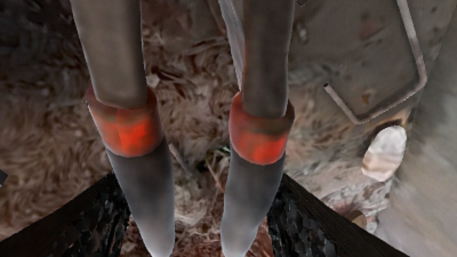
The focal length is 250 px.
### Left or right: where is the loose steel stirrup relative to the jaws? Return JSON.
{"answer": "right"}

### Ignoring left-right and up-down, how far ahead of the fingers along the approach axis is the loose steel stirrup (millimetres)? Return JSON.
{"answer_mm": 117}

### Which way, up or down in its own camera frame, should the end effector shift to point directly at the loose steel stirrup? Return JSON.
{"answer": "up"}

